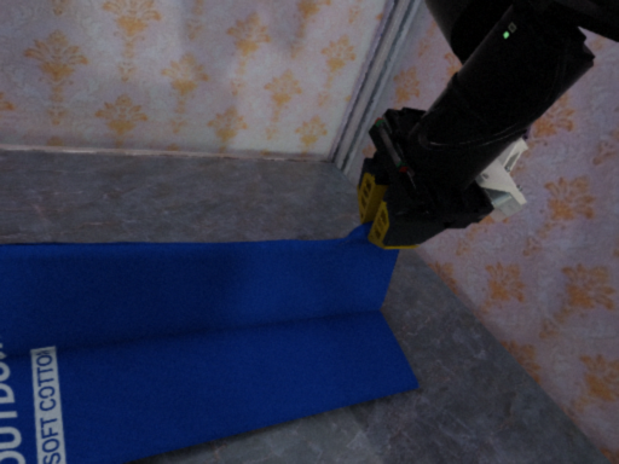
Query: How far does point column 372, row 111 lie from the point of view of this shot?
a. 46 inches
b. 18 inches
c. 29 inches
d. 11 inches
Result: c
Query: Which is nearest the camera out of point column 179, row 22 and point column 192, row 157?
a. point column 192, row 157
b. point column 179, row 22
Result: b
Query: Is point column 46, row 416 nearer the camera than point column 589, row 297, or is it the reverse?
a. point column 589, row 297
b. point column 46, row 416
Result: b
